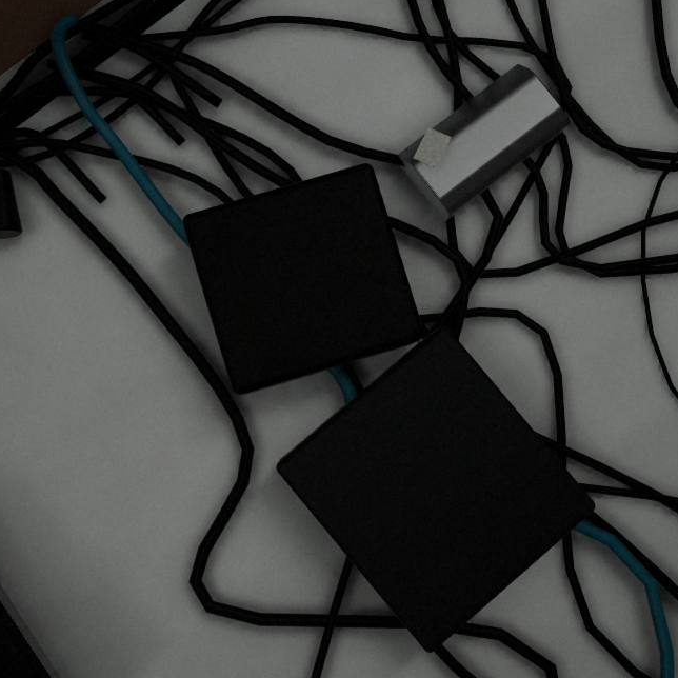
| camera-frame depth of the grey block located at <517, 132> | 61.6 cm |
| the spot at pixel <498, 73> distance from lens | 64.7 cm |
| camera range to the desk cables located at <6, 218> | 60.5 cm |
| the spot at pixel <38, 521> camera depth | 61.6 cm |
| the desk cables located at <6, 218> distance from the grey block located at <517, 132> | 31.9 cm |
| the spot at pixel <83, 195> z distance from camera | 63.2 cm |
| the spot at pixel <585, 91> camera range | 64.8 cm |
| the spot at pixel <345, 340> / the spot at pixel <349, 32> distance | 21.5 cm |
